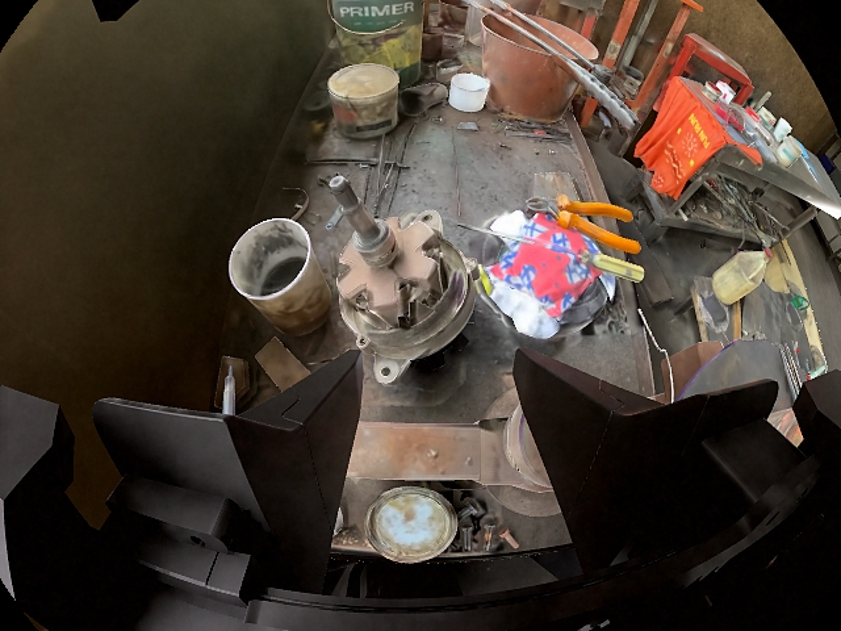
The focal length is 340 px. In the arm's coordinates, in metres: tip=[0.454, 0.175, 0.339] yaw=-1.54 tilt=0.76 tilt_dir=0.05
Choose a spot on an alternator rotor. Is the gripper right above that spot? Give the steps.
Alternator rotor: pixel (401, 279)
Spot straight below the gripper: (419, 423)
Error right in the picture ≈ -0.016 m
Error up in the picture ≈ 0.109 m
Picture right, in the arm's axes = (cos(yaw), sin(yaw)) = (cos(-1.54), sin(-1.54)) = (0.031, -1.000)
Picture up, in the arm's axes = (-sin(yaw), cos(yaw)) = (1.000, 0.031)
Move = error right · picture right + error up · picture up = -0.016 · (0.031, -1.000) + 0.109 · (1.000, 0.031) = (0.109, 0.019) m
Target = tip + move = (0.454, 0.175) + (0.109, 0.019) = (0.563, 0.194) m
Distance to move = √(0.109² + 0.019²) = 0.111 m
Lined up (within 0.02 m)? 0.111 ≥ 0.02, so no
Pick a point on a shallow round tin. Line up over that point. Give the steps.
Shallow round tin: pixel (400, 515)
Spot straight below the gripper: (419, 423)
Error right in the picture ≈ -0.021 m
Error up in the picture ≈ -0.091 m
Picture right, in the arm's axes = (cos(yaw), sin(yaw)) = (cos(-1.54), sin(-1.54)) = (0.031, -1.000)
Picture up, in the arm's axes = (-sin(yaw), cos(yaw)) = (1.000, 0.031)
Move = error right · picture right + error up · picture up = -0.021 · (0.031, -1.000) + (-0.091) · (1.000, 0.031) = (-0.092, 0.018) m
Target = tip + move = (0.454, 0.175) + (-0.092, 0.018) = (0.362, 0.193) m
Distance to move = √((-0.092)² + 0.018²) = 0.094 m
Lined up before moving (within 0.02 m)? 0.094 ≥ 0.02, so no
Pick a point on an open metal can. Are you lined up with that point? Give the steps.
Open metal can: pixel (296, 308)
Spot straight below the gripper: (419, 423)
Error right in the picture ≈ -0.120 m
Error up in the picture ≈ 0.104 m
Picture right, in the arm's axes = (cos(yaw), sin(yaw)) = (cos(-1.54), sin(-1.54)) = (0.031, -1.000)
Picture up, in the arm's axes = (-sin(yaw), cos(yaw)) = (1.000, 0.031)
Move = error right · picture right + error up · picture up = -0.120 · (0.031, -1.000) + 0.104 · (1.000, 0.031) = (0.100, 0.123) m
Target = tip + move = (0.454, 0.175) + (0.100, 0.123) = (0.554, 0.298) m
Distance to move = √(0.100² + 0.123²) = 0.159 m
Lined up (within 0.02 m)? 0.159 ≥ 0.02, so no
